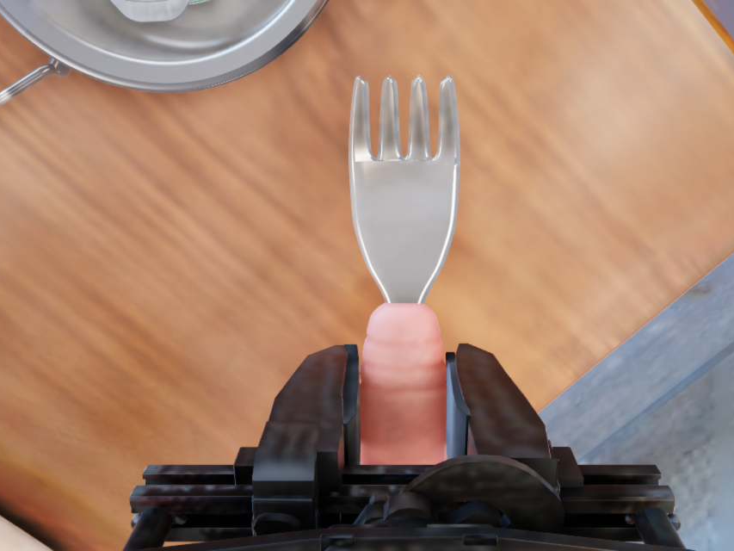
Pick the farther one: the fork at (403, 193) or pixel (563, 238).
Answer:
Probably pixel (563, 238).
the depth at pixel (348, 418)?
Answer:
The camera is 13.2 centimetres from pixel (348, 418).
need distance pixel (295, 494) to pixel (348, 418)
Answer:
Roughly 1.9 centimetres.
